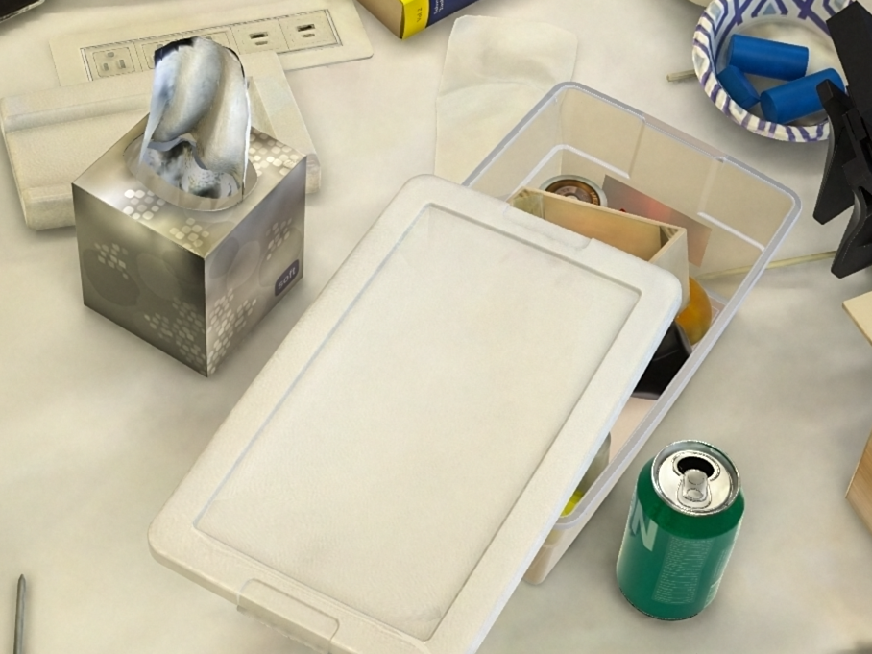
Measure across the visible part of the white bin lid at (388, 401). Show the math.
True span ≈ 20.7 cm
Endpoints: (285, 338), (563, 508)
Apparent span = √((563 - 285)² + (508 - 338)²) = 326 px
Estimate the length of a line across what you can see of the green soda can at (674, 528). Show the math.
True span ≈ 6.6 cm
Endpoints: (628, 517), (734, 543)
Apparent span = √((734 - 628)² + (543 - 517)²) = 109 px
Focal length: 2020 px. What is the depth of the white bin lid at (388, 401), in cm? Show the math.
Depth = focal length · true span / apparent span = 2020 · 20.7 / 326 = 128.3 cm
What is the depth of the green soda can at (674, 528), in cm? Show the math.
Depth = focal length · true span / apparent span = 2020 · 6.6 / 109 = 122.3 cm
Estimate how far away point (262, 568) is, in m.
1.153
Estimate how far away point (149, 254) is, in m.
1.316
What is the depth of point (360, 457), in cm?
120.6
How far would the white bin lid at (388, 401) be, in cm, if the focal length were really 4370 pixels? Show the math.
Depth = focal length · true span / apparent span = 4370 · 20.7 / 326 = 277.5 cm
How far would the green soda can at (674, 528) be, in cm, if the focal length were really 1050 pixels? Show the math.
Depth = focal length · true span / apparent span = 1050 · 6.6 / 109 = 63.6 cm
